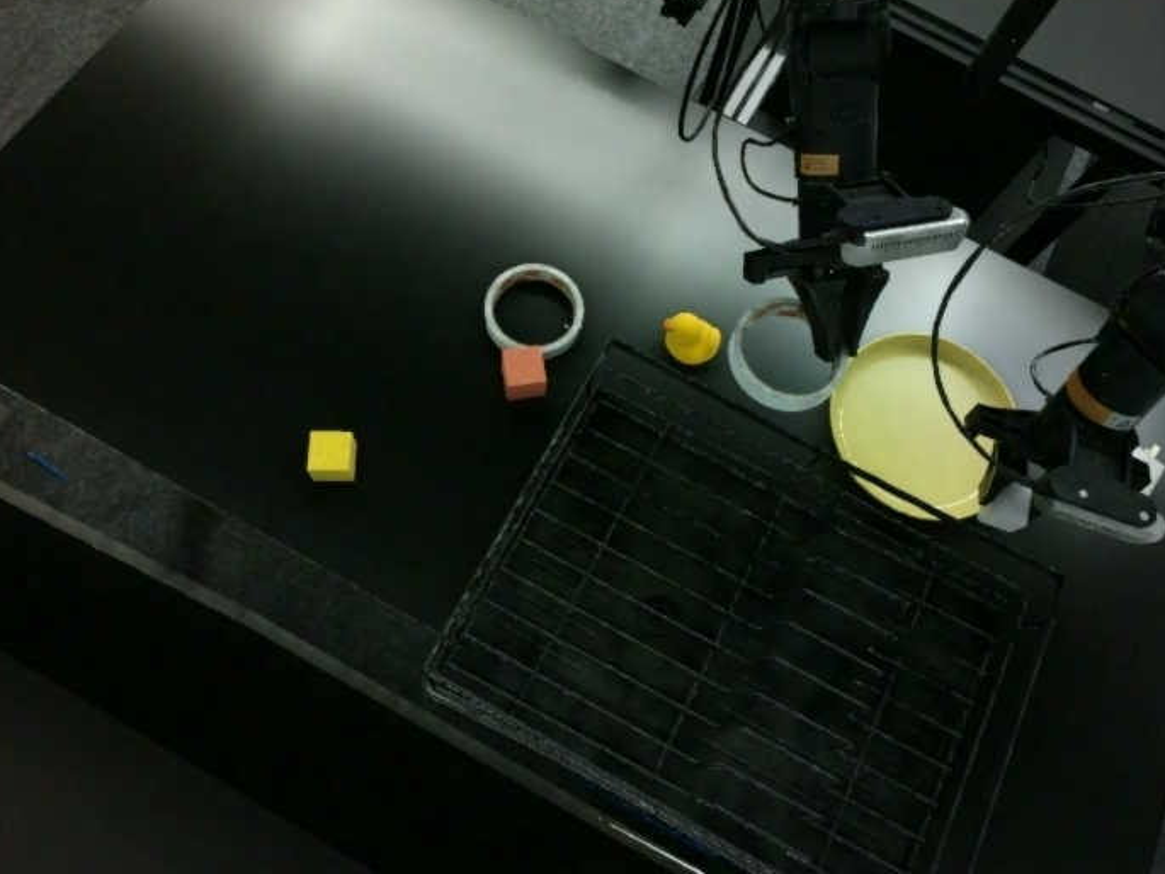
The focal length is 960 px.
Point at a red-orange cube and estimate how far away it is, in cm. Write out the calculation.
Pixel: (514, 366)
Edges: (520, 348), (527, 397)
Apparent size = sqrt((527 - 520)**2 + (397 - 348)**2) = 49 px
Physical size ~ 4.5 cm
Depth = focal length * physical size / apparent size = 960 * 4.5 / 49 = 88.2 cm
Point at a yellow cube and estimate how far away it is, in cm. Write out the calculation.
Pixel: (339, 446)
Edges: (332, 431), (332, 481)
Apparent size = 481 - 431 = 50 px
Physical size ~ 4.3 cm
Depth = focal length * physical size / apparent size = 960 * 4.3 / 50 = 82.6 cm
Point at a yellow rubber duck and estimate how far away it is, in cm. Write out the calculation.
Pixel: (698, 349)
Edges: (663, 326), (715, 352)
Apparent size = sqrt((715 - 663)**2 + (352 - 326)**2) = 58 px
Physical size ~ 5.5 cm
Depth = focal length * physical size / apparent size = 960 * 5.5 / 58 = 91.0 cm
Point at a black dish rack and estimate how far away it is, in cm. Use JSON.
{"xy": [601, 619], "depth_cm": 80.3}
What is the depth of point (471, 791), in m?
1.363
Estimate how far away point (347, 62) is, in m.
0.989
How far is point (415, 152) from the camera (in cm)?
95.9
